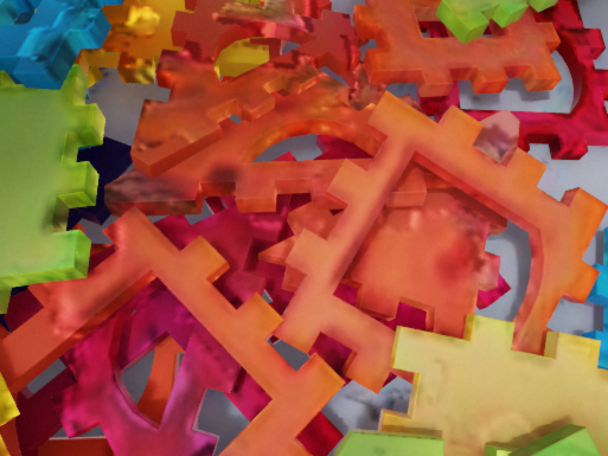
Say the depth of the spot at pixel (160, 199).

The spot at pixel (160, 199) is at a depth of 7.5 cm.

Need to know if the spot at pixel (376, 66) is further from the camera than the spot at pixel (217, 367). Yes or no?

yes

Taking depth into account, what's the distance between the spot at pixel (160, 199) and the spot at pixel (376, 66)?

The direct distance between the spot at pixel (160, 199) and the spot at pixel (376, 66) works out to 5.6 cm.

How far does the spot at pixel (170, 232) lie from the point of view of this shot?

The spot at pixel (170, 232) has a depth from the camera of 7.6 cm.

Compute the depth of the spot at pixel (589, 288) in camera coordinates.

From the viewpoint of this photo, the spot at pixel (589, 288) is 7.1 cm away.

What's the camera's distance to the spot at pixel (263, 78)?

The distance from the camera to the spot at pixel (263, 78) is 9.1 cm.

